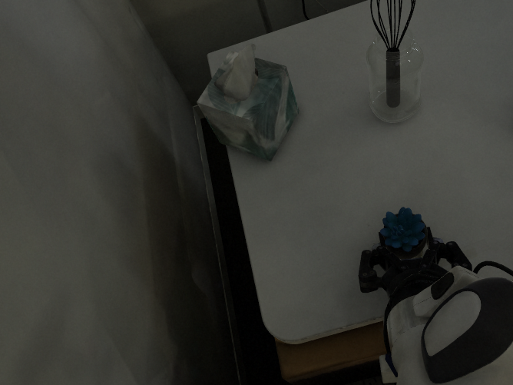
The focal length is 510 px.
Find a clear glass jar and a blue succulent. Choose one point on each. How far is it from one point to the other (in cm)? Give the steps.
Clear glass jar: pixel (395, 87), depth ≈ 79.5 cm
Blue succulent: pixel (402, 231), depth ≈ 69.0 cm
Offset across the image ≈ 21.5 cm
Depth offset = 79.5 - 69.0 = 10.5 cm
Straight-line distance = √(offset across the image² + depth offset²) = √(21.5² + 10.5²) = 23.9 cm
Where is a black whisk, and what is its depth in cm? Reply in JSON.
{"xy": [394, 50], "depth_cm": 78.3}
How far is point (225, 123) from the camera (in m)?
0.859
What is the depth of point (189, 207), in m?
1.361
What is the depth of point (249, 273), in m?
1.553
